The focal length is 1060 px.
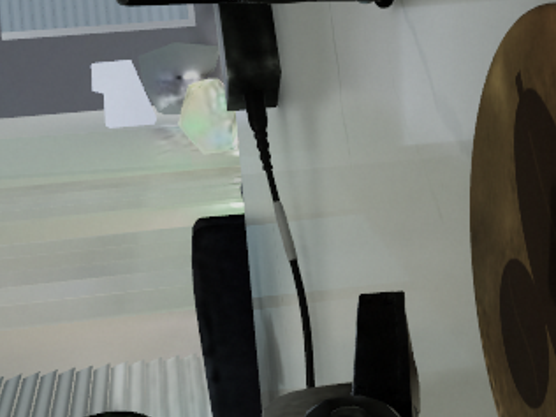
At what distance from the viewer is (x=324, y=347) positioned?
22.61 inches

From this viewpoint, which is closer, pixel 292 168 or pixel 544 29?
pixel 544 29

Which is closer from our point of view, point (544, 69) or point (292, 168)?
point (544, 69)

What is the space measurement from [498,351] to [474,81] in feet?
0.23

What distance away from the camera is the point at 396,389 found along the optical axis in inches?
5.18

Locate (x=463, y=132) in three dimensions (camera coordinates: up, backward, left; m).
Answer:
(0.019, -0.263, -0.046)

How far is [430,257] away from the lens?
0.31m

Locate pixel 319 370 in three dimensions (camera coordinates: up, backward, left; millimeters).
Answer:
(-94, -609, -24)

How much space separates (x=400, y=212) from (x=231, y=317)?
104.1 centimetres

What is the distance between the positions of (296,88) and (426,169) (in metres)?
0.28

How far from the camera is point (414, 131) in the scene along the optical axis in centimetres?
31.6

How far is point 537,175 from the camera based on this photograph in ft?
0.60

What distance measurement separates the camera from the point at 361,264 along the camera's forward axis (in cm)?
43.1

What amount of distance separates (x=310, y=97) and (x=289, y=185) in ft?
0.46

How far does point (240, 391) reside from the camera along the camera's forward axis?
4.617 feet

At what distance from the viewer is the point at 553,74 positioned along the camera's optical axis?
171 mm
